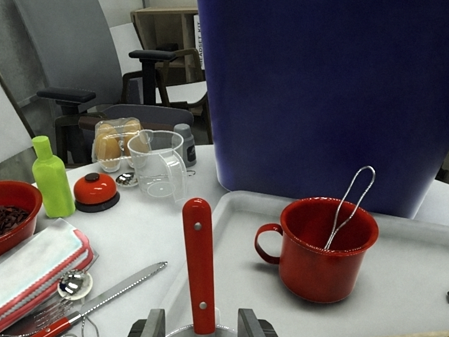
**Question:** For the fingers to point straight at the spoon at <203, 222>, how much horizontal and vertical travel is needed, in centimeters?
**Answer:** Right 0.2 cm and up 4.7 cm

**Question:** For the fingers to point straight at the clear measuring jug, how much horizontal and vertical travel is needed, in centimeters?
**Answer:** Left 6.3 cm and up 10.0 cm

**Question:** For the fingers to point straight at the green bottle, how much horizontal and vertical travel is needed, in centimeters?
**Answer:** Left 20.9 cm and up 7.4 cm

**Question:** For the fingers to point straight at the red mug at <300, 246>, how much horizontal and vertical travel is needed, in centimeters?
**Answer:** Right 9.6 cm and up 1.1 cm

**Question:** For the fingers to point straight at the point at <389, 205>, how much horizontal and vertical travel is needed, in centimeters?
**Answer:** Right 23.7 cm and up 4.3 cm

